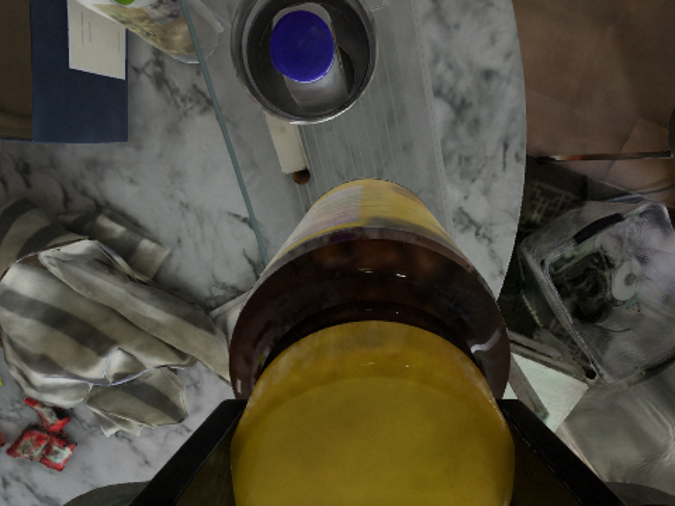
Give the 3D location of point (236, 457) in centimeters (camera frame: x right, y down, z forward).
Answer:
(-1.8, 3.7, 6.9)

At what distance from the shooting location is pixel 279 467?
0.069 meters

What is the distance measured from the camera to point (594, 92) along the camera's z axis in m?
1.017

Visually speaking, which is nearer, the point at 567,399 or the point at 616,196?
the point at 567,399

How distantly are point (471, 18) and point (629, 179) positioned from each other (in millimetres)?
1046

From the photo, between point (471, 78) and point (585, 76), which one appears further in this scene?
point (585, 76)

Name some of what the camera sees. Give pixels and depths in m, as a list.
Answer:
- red wrapped sweet [24,443]: 0.530 m
- striped cloth [38,309]: 0.420 m

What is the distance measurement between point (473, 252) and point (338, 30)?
0.262 meters

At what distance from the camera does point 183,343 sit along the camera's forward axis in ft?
1.398

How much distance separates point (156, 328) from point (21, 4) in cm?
33.4

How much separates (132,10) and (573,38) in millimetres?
1125

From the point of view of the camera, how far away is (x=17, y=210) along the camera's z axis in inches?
15.95

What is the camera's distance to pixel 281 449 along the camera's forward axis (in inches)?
2.67

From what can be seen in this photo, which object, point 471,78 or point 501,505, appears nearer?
point 501,505

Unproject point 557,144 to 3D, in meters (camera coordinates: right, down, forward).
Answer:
(0.647, -0.318, 1.066)

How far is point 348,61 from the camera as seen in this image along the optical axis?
1.198 ft

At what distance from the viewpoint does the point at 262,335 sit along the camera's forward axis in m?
0.097

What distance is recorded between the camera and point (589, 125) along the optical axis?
1.044 m
